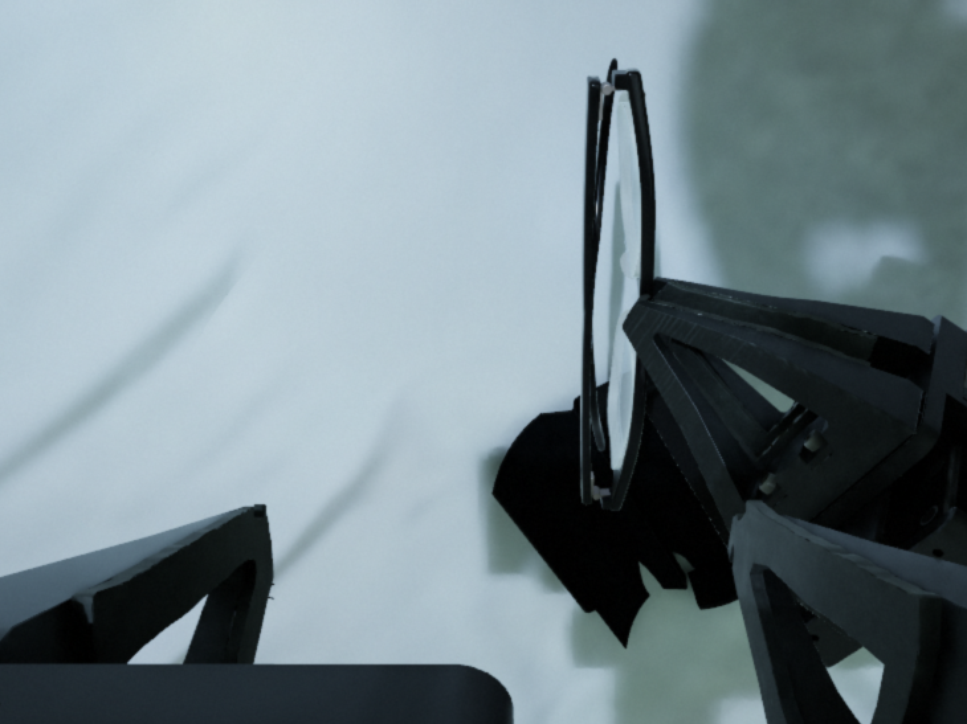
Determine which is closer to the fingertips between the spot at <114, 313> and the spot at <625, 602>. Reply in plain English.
Comparing the spot at <114, 313> with the spot at <625, 602>, the fingertips are nearer to the spot at <114, 313>.
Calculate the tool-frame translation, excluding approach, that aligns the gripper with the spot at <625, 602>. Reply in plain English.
To line the gripper up with the spot at <625, 602> in its own frame, it should move 0.073 m to the right and 0.213 m down.
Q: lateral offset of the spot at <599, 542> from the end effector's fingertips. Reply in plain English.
The arm's lateral step to align the jaws with the spot at <599, 542> is 0.055 m to the right.
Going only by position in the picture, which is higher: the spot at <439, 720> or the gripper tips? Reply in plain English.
The gripper tips are higher in the picture.
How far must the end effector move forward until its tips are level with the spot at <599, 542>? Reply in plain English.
The axial distance from the jaws to the spot at <599, 542> is 0.245 m.
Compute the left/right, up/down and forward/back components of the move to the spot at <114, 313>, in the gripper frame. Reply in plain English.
In the end effector's frame, the offset from the fingertips to the spot at <114, 313> is 0.161 m to the left, 0.016 m down and 0.189 m forward.
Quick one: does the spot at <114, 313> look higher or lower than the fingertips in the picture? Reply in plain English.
In the picture, the spot at <114, 313> appears higher than the fingertips.
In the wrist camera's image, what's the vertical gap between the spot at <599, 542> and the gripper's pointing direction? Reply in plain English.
The TCP, moving up or down in the tool frame to center on the spot at <599, 542>, needs to go 0.167 m down.
